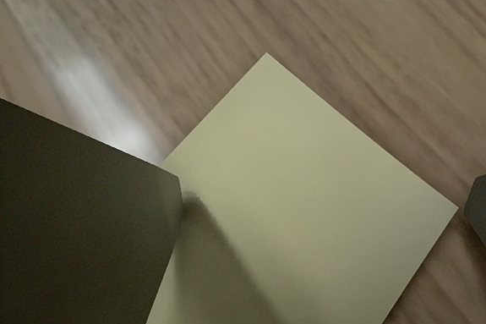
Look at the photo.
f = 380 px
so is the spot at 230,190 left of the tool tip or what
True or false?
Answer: true
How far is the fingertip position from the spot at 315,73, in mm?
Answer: The spot at 315,73 is located 43 mm from the end effector's fingertips.
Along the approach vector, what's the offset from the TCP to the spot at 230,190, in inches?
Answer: Only counting the approach direction, the spot at 230,190 is forward of the fingertip plane by 0.2 in.
